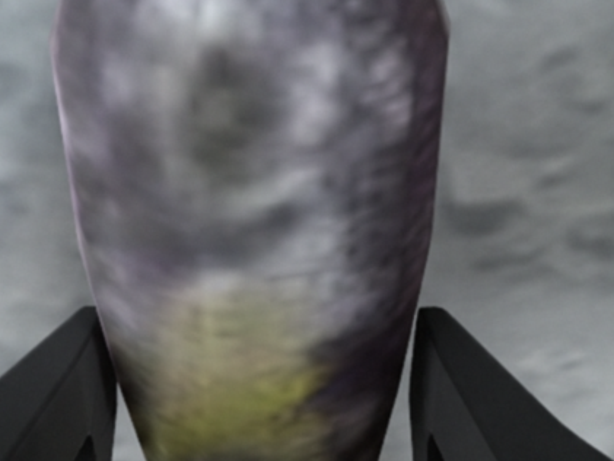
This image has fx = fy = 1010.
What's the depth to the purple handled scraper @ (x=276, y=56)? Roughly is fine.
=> 0.08m.
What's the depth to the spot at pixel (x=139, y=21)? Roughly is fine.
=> 0.08m.
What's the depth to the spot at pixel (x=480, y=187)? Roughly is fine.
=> 0.14m.
